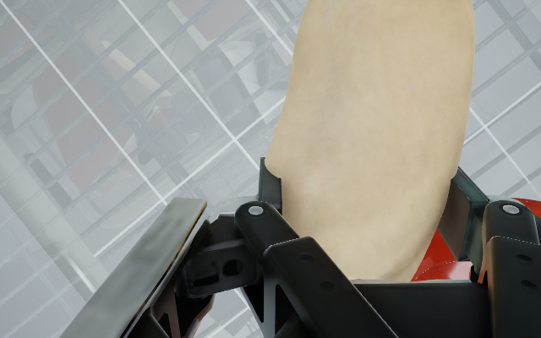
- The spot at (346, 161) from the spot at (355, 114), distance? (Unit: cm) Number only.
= 1.5
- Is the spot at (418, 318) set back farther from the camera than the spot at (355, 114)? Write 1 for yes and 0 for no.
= 0
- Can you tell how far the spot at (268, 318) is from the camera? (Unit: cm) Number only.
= 10.6
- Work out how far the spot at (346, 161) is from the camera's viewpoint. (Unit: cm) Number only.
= 13.3
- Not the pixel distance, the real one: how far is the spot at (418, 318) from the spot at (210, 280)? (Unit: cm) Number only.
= 5.6
